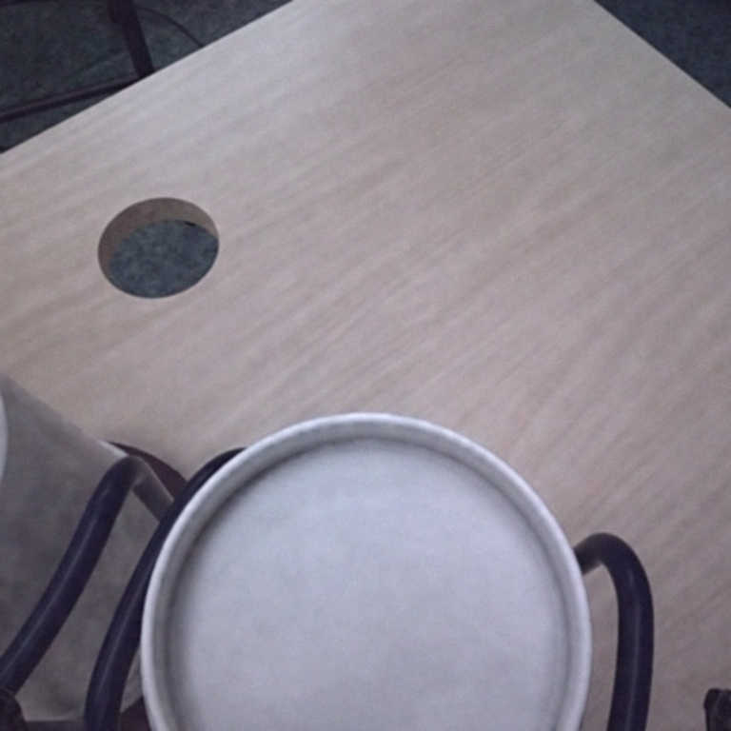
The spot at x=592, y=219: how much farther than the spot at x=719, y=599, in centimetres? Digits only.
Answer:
7.0
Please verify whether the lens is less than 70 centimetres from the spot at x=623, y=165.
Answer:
yes
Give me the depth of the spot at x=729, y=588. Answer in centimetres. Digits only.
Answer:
28.4
